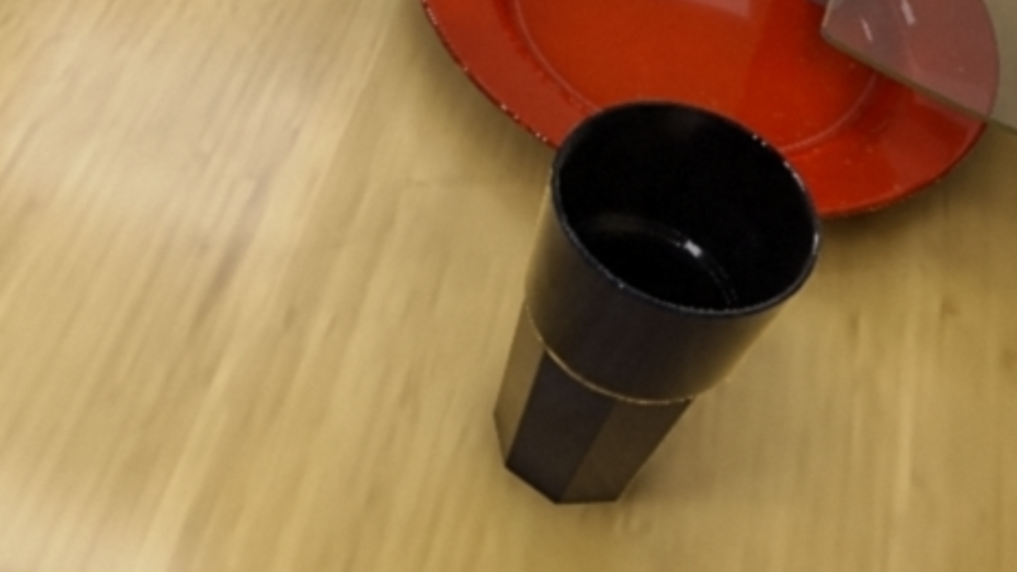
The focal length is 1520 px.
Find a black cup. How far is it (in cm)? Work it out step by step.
Position in the image: (698, 218)
Endpoints: (537, 225), (727, 377)
Size in pixels = sqrt((727 - 537)^2 + (377 - 225)^2) = 243 px
True size ≈ 7.1 cm
Distance = focal length * true size / size in pixels = 1520 * 7.1 / 243 = 44.4 cm
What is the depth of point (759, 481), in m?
0.527
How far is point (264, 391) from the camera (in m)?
0.517
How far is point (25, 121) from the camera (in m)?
0.575
